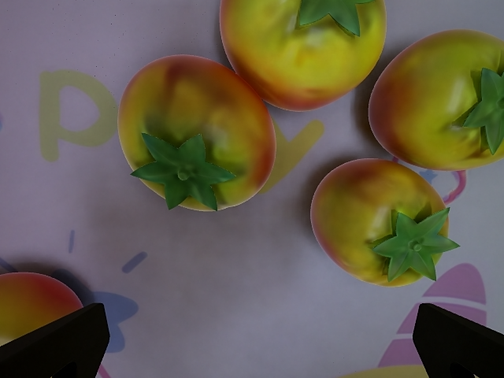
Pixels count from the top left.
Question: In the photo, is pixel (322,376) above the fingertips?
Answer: No

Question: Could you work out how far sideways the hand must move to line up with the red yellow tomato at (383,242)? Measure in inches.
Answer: Right: 2.3 inches

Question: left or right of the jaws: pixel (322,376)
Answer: Right

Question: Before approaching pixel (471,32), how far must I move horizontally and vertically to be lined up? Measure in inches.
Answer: Right: 3.7 inches and up: 3.7 inches

